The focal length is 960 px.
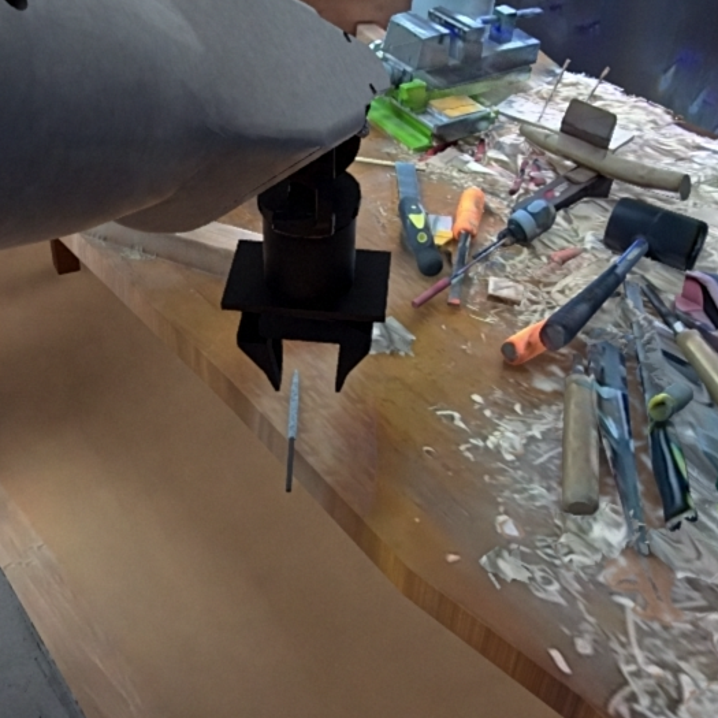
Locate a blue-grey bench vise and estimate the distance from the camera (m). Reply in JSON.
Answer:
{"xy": [426, 96], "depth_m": 1.158}

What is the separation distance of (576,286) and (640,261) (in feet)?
0.253

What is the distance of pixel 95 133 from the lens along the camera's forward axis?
0.993ft

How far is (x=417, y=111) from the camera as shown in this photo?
116.4 cm

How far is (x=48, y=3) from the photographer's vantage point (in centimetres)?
28.5

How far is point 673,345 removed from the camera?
0.864m

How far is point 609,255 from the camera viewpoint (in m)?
0.991

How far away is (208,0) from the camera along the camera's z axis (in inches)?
15.29

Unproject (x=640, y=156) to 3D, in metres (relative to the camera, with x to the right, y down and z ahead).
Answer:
(0.344, -0.247, 1.158)

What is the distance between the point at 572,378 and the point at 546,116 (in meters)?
0.514

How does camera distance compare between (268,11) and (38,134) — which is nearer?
(38,134)

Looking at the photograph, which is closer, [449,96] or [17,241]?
[17,241]

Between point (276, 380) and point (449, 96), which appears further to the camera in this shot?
point (449, 96)

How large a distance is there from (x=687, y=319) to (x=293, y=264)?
468mm

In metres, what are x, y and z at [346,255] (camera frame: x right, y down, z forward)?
(-0.007, -0.063, 0.583)

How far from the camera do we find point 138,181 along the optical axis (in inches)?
13.39

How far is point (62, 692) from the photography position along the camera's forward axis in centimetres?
111.2

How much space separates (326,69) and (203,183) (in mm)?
100
